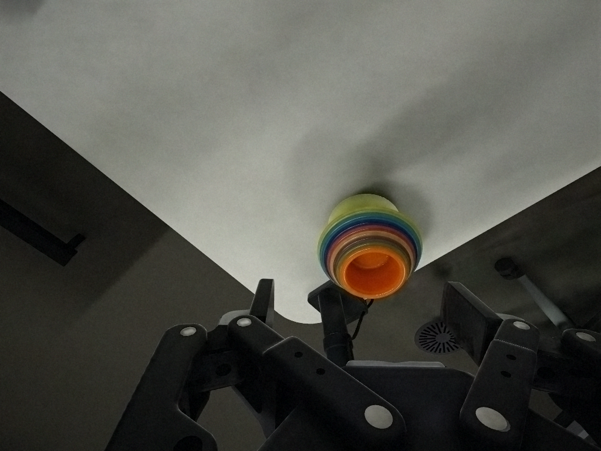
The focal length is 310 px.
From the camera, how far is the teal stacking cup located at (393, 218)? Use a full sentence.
From where the picture was taken, the teal stacking cup located at (393, 218) is about 23.5 cm away.
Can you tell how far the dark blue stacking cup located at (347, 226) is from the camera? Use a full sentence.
The range from the camera to the dark blue stacking cup located at (347, 226) is 23.8 cm.
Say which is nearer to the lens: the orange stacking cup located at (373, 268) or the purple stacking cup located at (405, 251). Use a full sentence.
Comparing the orange stacking cup located at (373, 268) and the purple stacking cup located at (405, 251), the smaller distance from the camera belongs to the purple stacking cup.
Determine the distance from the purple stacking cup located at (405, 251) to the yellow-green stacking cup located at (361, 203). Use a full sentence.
The vector from the purple stacking cup located at (405, 251) to the yellow-green stacking cup located at (361, 203) has a length of 5.6 cm.
